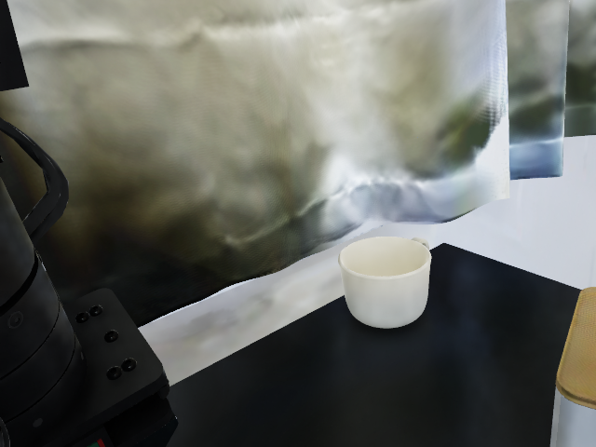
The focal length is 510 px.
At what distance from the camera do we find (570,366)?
29.2cm

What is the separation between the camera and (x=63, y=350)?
0.18 m

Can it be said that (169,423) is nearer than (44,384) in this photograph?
No

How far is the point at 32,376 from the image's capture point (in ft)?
0.54

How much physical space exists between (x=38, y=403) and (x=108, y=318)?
54 millimetres

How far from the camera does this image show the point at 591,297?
0.35 metres

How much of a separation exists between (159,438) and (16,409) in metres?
0.06

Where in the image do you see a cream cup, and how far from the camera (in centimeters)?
(388,285), 46.2 centimeters

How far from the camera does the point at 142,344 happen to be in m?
0.21

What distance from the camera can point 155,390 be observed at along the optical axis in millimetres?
196

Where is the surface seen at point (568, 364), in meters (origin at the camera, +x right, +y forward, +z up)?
(0.157, 0.293, -0.082)

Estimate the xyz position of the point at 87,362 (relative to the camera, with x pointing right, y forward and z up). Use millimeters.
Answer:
(-84, 202, -56)

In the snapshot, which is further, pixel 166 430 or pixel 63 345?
pixel 166 430

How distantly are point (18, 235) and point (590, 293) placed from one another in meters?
0.36

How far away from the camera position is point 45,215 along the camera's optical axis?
20.5cm

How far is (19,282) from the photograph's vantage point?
0.508 feet

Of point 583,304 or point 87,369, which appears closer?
point 87,369

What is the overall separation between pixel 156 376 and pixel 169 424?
0.03 meters
